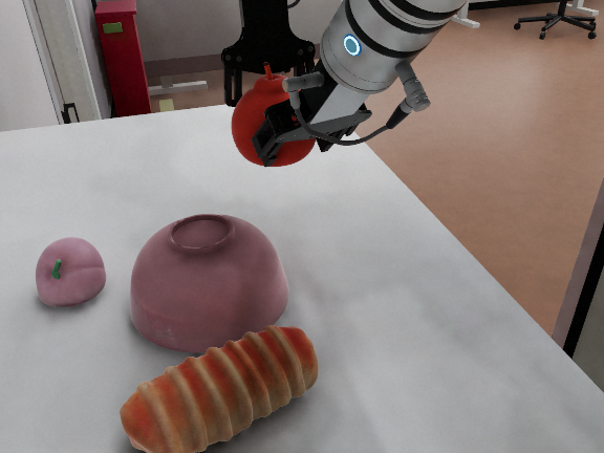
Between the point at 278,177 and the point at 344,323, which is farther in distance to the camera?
the point at 278,177

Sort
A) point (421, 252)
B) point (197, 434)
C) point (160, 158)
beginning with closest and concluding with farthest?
1. point (197, 434)
2. point (421, 252)
3. point (160, 158)

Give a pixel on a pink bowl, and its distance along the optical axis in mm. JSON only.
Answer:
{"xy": [199, 279], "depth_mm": 425}

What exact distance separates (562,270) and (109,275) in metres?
1.58

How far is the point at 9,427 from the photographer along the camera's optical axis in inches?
14.98

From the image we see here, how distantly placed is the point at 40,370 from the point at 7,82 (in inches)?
34.93

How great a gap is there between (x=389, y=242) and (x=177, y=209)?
259mm

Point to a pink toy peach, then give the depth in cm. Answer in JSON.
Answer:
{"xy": [81, 278], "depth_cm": 48.3}

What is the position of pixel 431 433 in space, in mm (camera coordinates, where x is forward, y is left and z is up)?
(369, -90, -144)

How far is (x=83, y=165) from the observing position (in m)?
0.76

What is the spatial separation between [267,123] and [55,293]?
254mm

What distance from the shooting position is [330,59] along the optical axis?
336 millimetres

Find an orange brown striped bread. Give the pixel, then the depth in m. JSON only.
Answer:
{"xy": [249, 393], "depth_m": 0.360}

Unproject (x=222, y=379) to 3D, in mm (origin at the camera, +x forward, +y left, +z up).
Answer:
(362, 55, -105)

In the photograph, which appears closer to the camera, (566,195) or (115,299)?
(115,299)

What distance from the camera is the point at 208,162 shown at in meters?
0.75

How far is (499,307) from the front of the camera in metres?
0.48

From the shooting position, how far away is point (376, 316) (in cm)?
47.2

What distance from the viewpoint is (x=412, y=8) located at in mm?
272

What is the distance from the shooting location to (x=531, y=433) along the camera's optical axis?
36.8cm
